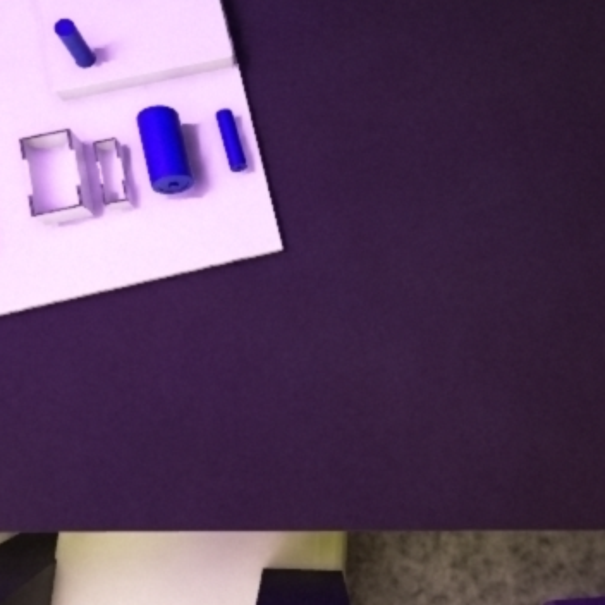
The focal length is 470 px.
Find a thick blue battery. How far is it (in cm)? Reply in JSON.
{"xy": [167, 160], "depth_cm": 35.4}
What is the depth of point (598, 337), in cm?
38.2
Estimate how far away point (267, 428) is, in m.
0.36
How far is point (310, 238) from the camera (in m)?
0.39
